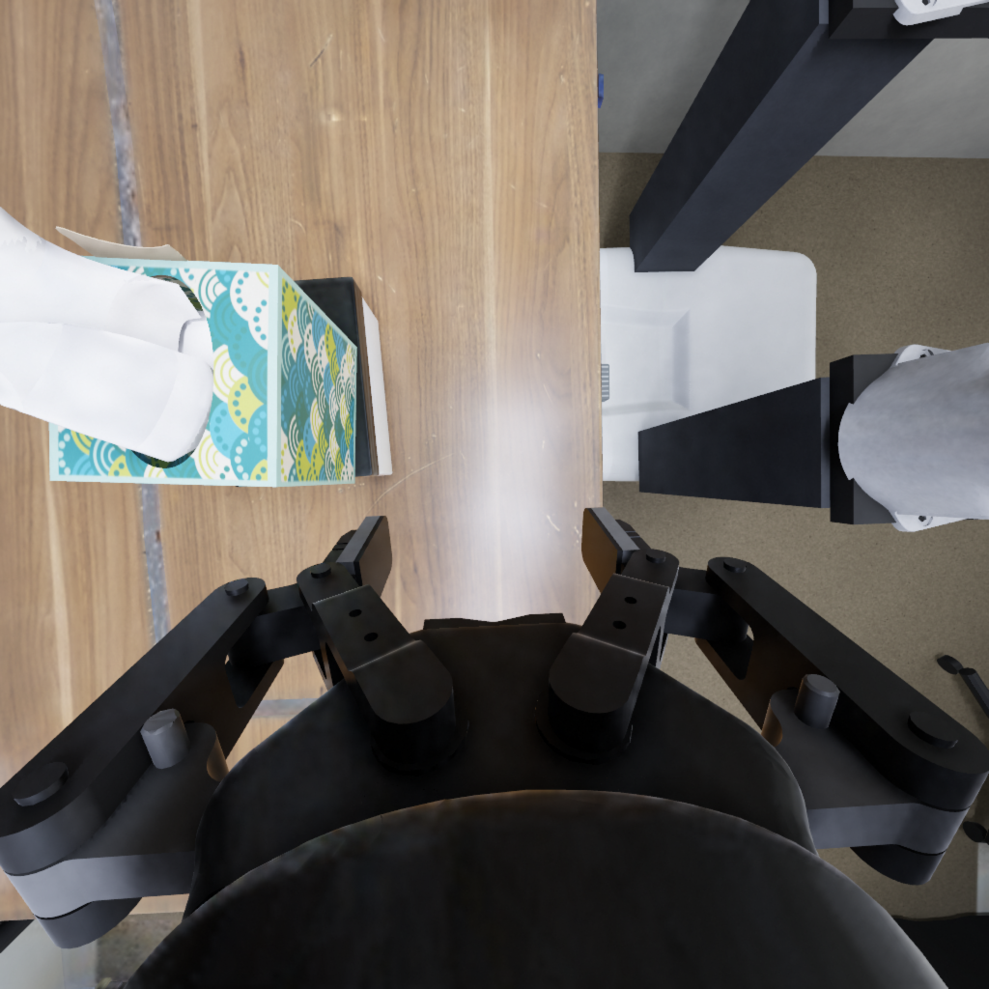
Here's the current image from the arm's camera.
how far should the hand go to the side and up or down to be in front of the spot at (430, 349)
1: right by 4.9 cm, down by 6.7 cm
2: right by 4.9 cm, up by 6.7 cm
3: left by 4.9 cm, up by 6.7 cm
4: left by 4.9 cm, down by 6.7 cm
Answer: 3
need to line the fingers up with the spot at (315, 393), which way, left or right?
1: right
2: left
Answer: 2
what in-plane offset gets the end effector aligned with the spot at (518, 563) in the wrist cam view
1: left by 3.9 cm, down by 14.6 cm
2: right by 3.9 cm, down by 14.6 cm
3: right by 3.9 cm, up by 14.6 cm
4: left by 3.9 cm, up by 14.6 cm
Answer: 2
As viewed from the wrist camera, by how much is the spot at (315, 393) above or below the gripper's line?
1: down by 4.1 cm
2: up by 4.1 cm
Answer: 2
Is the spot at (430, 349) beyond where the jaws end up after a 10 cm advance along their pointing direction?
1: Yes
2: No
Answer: 1
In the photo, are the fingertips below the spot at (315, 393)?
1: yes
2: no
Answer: 1
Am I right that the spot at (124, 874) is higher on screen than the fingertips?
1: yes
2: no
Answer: 2
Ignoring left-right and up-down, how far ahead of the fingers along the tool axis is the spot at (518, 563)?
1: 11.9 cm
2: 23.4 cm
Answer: 2
